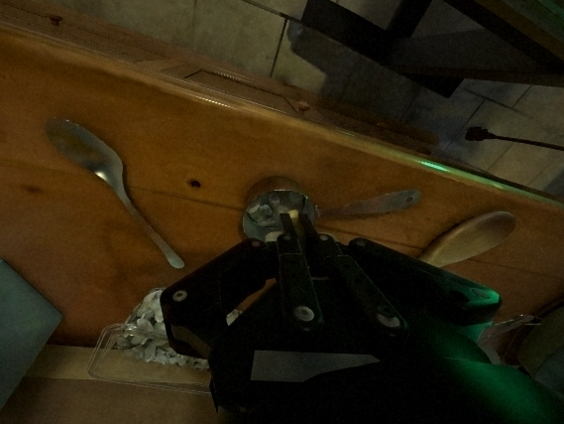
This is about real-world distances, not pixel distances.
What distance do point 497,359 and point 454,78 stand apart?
907mm

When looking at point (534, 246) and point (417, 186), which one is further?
point (534, 246)

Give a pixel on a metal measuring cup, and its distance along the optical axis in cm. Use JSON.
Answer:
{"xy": [364, 207], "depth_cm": 19.8}

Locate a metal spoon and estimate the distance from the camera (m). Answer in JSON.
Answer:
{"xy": [90, 157], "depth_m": 0.153}

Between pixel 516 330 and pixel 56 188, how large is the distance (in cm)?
67.2

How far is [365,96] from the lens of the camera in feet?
3.35

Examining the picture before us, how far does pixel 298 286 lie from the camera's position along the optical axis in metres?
0.08

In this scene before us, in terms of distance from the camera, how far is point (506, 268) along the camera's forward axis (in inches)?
12.62

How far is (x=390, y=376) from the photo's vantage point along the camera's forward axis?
3.5 cm

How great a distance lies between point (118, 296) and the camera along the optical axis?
0.826ft

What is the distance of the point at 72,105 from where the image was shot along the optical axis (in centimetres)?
13.7

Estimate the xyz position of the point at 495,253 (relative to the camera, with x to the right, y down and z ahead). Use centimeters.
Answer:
(24.3, 5.2, 29.9)

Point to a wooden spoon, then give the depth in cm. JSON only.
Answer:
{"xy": [497, 226], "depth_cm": 25.7}

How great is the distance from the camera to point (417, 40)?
2.282 ft

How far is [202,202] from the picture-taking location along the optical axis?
0.642 ft

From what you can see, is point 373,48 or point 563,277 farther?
point 373,48

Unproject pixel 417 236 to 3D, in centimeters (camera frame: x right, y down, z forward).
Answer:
(14.0, 2.9, 26.3)

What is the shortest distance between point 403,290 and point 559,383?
52.6 cm

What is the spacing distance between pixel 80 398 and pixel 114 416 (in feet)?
0.17

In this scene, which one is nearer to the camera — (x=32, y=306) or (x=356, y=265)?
(x=356, y=265)
